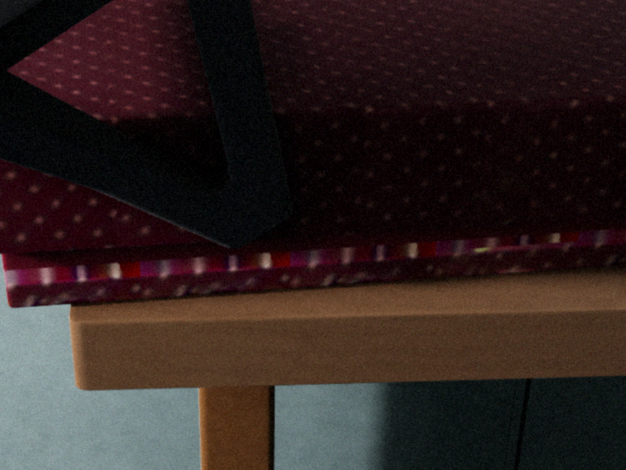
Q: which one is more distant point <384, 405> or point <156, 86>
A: It would be point <384, 405>.
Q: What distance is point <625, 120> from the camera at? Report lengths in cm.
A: About 25.2cm.
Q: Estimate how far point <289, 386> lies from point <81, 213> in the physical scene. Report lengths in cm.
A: It's about 77.9cm.
